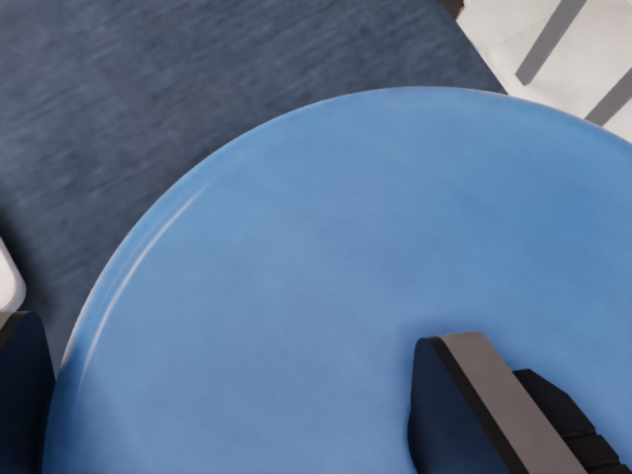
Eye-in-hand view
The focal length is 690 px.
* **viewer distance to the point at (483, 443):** 7 centimetres
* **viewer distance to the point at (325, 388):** 9 centimetres
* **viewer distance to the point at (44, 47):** 19 centimetres
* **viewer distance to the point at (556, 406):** 7 centimetres
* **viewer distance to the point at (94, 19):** 19 centimetres
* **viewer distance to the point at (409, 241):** 9 centimetres
